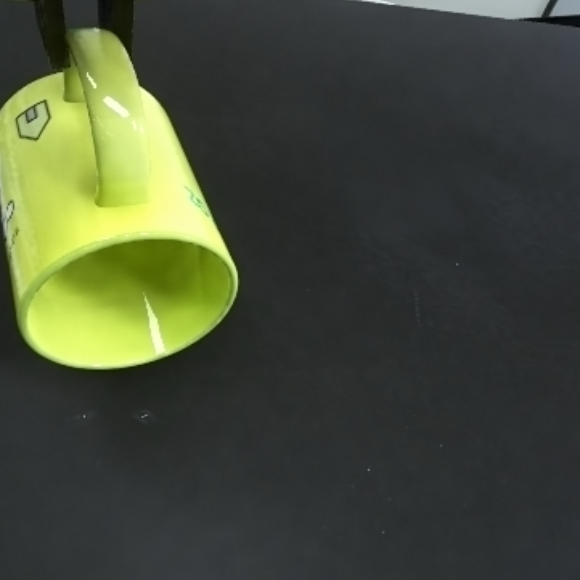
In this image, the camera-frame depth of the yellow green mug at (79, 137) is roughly 8.0 inches.
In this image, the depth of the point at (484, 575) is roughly 9.4 inches.
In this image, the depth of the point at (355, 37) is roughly 21.4 inches.
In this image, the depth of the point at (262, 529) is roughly 9.2 inches.
